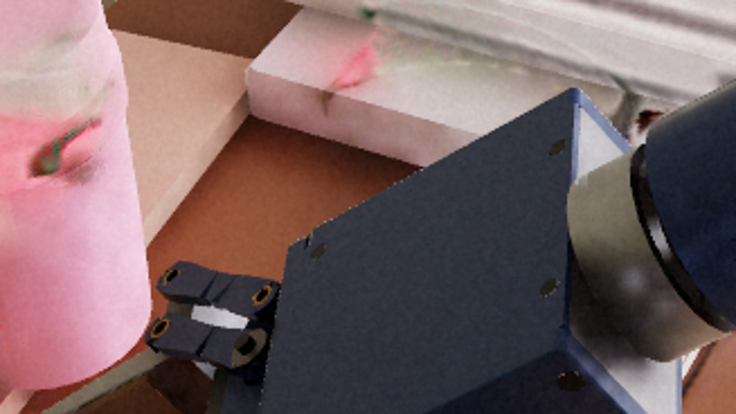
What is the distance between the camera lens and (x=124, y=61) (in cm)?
91.9

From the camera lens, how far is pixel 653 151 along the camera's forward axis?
486 mm

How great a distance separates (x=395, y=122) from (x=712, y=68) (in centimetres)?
11.1

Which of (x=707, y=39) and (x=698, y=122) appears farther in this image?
(x=707, y=39)

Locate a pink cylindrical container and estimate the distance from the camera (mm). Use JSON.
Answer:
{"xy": [46, 138], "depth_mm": 728}

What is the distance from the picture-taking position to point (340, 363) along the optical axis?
0.518 m

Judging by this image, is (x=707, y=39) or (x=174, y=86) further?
(x=174, y=86)

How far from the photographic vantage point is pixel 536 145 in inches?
20.65

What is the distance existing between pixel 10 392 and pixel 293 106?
0.165 meters

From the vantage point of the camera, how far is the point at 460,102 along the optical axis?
2.851 feet

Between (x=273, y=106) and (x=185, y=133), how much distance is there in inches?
1.36

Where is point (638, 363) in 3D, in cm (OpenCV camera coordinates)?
(5.4, 3.1, 49.4)

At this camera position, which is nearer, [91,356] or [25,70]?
[25,70]

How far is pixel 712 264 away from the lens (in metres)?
0.477

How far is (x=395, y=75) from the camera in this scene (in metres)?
0.883

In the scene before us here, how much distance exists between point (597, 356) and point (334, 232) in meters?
0.095

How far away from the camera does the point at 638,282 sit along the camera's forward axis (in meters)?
0.487

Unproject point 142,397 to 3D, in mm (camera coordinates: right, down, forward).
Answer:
(-54, 45, 594)
